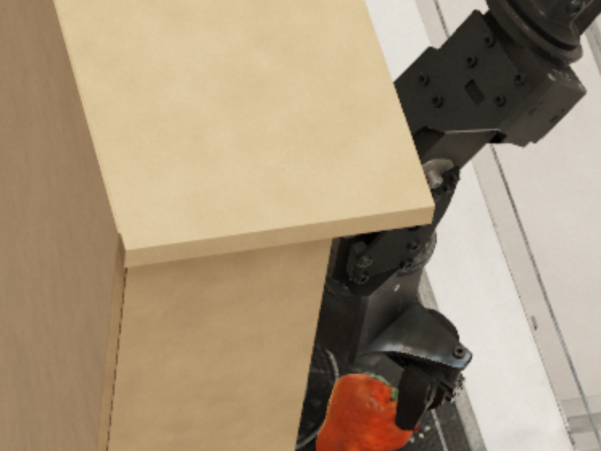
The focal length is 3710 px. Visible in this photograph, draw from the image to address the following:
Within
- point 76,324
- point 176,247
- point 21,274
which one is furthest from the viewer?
point 21,274

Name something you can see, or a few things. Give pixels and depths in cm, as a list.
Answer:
- red strawberry (353, 432): 168.4 cm

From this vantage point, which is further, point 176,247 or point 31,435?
point 31,435

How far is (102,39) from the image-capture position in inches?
51.20

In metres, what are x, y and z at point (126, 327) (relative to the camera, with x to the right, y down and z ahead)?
(-0.061, 0.036, 1.294)

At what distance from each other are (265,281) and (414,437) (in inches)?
17.03

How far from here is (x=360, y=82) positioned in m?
1.300

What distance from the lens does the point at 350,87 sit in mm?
1298

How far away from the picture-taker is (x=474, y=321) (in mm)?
1767

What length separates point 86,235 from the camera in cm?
131.2

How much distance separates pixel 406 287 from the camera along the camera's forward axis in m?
1.596

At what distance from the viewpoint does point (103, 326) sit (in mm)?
1302

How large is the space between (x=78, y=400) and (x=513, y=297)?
441 millimetres

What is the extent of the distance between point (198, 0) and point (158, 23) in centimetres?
1.8

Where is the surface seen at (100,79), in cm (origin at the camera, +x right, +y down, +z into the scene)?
(-6.9, -5.1, 128.9)

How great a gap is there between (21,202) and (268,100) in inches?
7.19

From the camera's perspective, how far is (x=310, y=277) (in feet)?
4.280

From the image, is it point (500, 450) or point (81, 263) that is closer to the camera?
point (81, 263)
